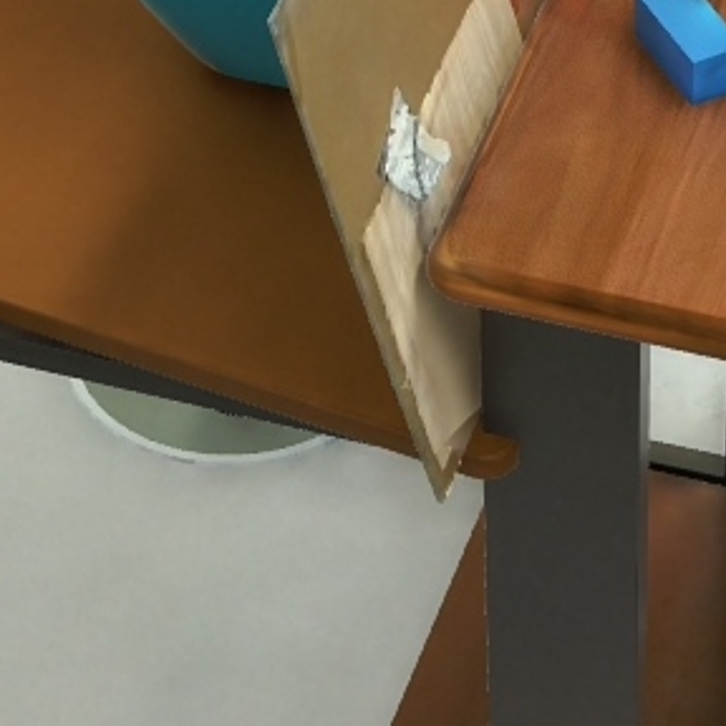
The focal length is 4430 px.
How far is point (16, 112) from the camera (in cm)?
237.4
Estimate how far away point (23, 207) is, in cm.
231.9
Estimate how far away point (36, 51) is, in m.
2.41
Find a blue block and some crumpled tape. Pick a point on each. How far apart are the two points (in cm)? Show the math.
Blue block: pixel (714, 51), depth ≈ 215.4 cm
Crumpled tape: pixel (419, 170), depth ≈ 211.4 cm
Difference across the image ≈ 15.4 cm
Depth difference = 215.4 - 211.4 = 4.0 cm
Distance = √(difference across the image² + depth difference²) = √(15.4² + 4.0²) = 15.9 cm
